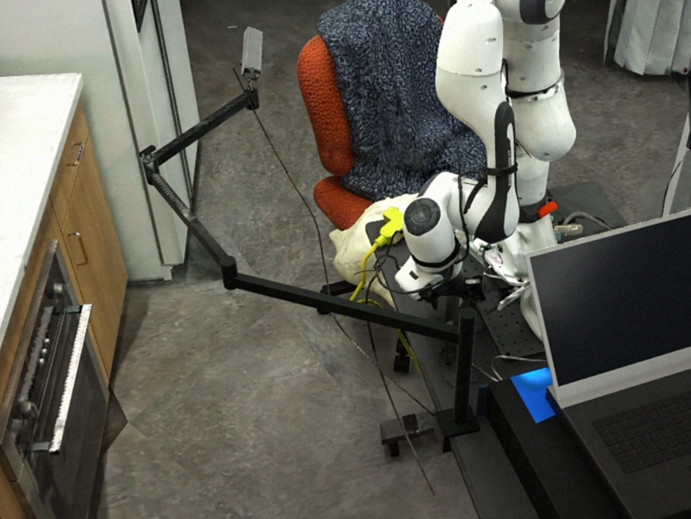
What's the length of the vector from the orange chair located at (338, 131) to the laptop located at (688, 448)? I need it in feet. No need to be exact. Leave out the unit.
4
Please report the distance between the lens and the orange chair located at (338, 131). I need it in feet. No need to be exact. Leave out the unit.
8
Depth to the laptop located at (688, 448), please. I need it in feet. No need to be exact. Leave out the unit.
5
When you look at this picture and think about how far things are from the camera, which would you say is nearer, pixel (174, 204) or pixel (579, 501)?
pixel (579, 501)
What's the 3D distance pixel (174, 204) to pixel (289, 164)? I need it in feet. No need to be exact. Leave out the unit.
6
How far is pixel (503, 139) from me, looking through this camera? I need it in feet. No need to be exact. Leave out the unit.
5
the depth at pixel (462, 448)? I need it in feet. No need to be exact. Leave out the unit.
5
